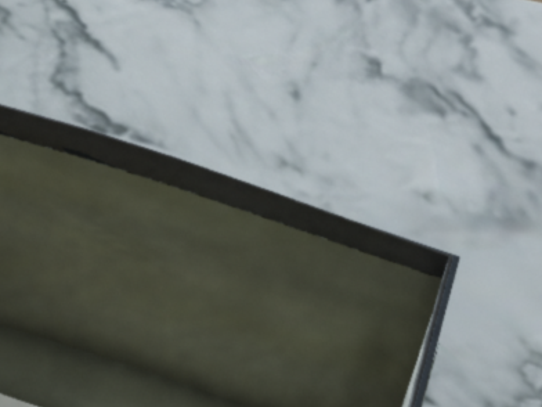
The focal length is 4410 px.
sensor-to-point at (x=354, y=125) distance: 1.9 m
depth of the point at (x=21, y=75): 1.9 m
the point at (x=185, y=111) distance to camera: 1.9 m
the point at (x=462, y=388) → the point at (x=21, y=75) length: 0.2 m
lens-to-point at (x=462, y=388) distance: 1.8 m
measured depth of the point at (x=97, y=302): 1.7 m
